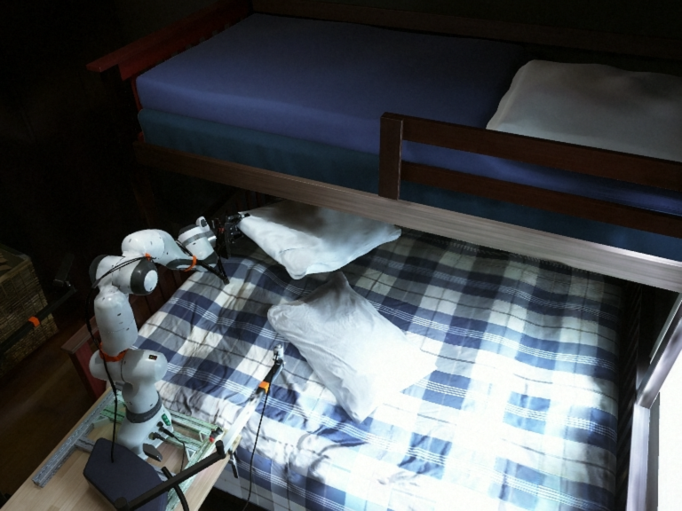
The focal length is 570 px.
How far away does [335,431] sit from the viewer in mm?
2150

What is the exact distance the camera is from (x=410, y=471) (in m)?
2.029

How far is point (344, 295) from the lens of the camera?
8.310ft

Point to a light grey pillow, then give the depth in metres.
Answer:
(332, 334), 2.364 metres

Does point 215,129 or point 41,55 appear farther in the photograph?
point 41,55

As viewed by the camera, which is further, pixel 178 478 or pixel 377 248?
pixel 377 248

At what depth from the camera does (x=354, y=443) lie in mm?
2115

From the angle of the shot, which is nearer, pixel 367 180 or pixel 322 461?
pixel 367 180

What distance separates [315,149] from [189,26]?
917mm

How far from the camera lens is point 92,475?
1.918 meters

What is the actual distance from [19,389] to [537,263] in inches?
113.06

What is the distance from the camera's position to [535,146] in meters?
1.580

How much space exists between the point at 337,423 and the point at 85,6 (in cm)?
249.0

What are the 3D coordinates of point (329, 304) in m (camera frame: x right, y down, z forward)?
(-0.053, 0.216, 2.503)

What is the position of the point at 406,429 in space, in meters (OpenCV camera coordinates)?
(0.247, 0.660, 2.156)

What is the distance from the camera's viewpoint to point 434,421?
2173 millimetres

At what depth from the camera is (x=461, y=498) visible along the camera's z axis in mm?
1951

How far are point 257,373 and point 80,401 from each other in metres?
1.315
